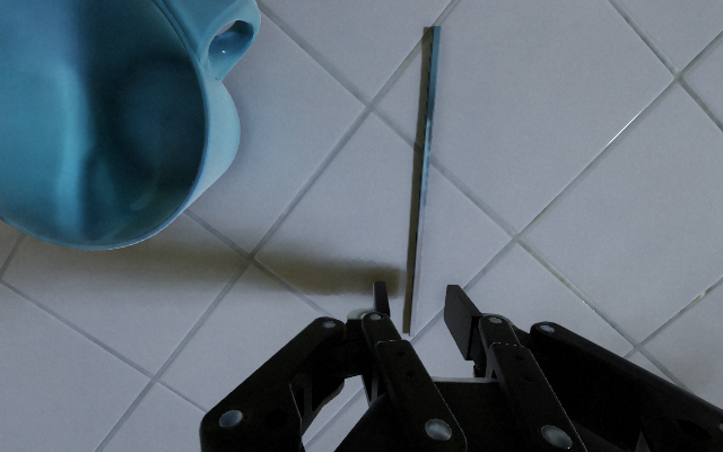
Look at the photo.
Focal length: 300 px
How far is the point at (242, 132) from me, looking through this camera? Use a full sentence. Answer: From where the picture was taken, the point at (242, 132) is about 16.3 cm away.
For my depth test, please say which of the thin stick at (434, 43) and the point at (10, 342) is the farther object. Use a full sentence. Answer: Out of the thin stick at (434, 43) and the point at (10, 342), the one further from the camera is the point at (10, 342).
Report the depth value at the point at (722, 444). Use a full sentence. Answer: The point at (722, 444) is at a depth of 6.8 cm.
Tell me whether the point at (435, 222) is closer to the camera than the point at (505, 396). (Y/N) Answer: N
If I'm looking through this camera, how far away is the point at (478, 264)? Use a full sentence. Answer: The range from the camera to the point at (478, 264) is 18.0 cm.
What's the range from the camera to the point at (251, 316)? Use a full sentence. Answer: In this image, the depth of the point at (251, 316) is roughly 19.1 cm.
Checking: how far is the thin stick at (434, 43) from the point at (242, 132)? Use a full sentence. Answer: A string stretched from the thin stick at (434, 43) to the point at (242, 132) would measure 10.9 cm.
